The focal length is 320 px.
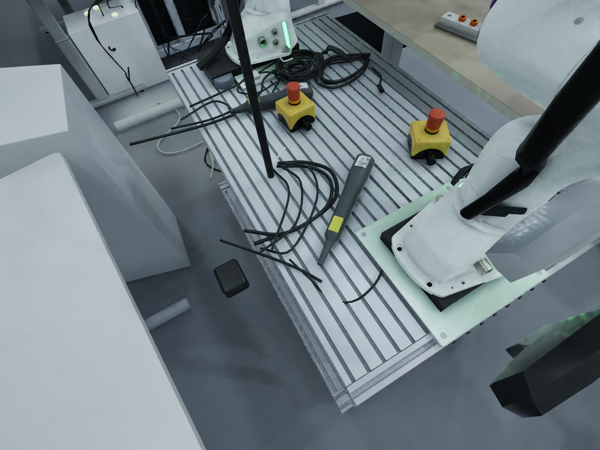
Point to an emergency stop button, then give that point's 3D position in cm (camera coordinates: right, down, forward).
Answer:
(298, 113), at (-0.4, -27.4, 77.7)

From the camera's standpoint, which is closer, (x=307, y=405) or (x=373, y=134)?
(x=373, y=134)

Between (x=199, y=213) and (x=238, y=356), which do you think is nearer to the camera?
(x=238, y=356)

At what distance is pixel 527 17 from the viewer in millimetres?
308

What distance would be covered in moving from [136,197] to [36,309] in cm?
55.8

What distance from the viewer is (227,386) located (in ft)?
3.93

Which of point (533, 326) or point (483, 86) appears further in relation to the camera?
point (533, 326)

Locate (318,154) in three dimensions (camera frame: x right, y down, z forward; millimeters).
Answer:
(44, -172, 771)

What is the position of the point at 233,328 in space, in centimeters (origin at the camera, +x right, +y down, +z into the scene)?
(-27.6, 42.8, 130.5)

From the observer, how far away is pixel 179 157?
182.4cm

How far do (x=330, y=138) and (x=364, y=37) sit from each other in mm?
1033

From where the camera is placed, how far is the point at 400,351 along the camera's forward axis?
53.2 centimetres

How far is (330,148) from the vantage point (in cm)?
78.6

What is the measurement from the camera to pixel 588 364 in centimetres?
22.9

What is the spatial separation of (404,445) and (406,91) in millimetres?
1129

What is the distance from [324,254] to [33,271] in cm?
57.6

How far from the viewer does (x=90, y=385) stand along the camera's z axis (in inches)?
20.18

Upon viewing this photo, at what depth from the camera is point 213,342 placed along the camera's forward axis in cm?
128.3
